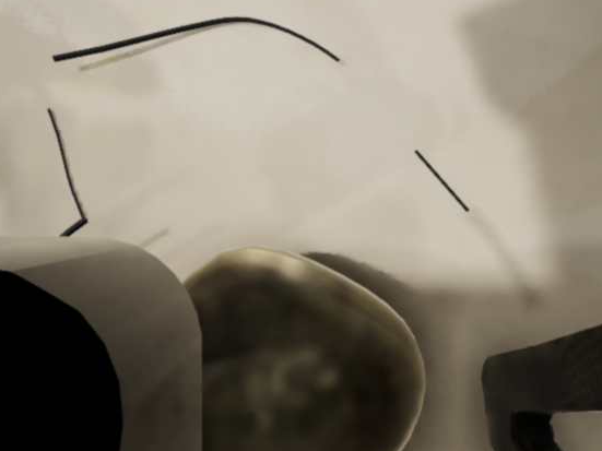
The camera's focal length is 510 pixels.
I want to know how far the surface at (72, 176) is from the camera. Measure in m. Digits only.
0.128
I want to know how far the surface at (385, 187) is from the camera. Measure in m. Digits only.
0.127
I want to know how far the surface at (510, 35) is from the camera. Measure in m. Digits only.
0.131
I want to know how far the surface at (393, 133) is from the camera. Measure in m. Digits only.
0.129
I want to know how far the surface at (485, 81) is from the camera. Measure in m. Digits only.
0.130
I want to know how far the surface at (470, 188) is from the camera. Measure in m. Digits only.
0.127
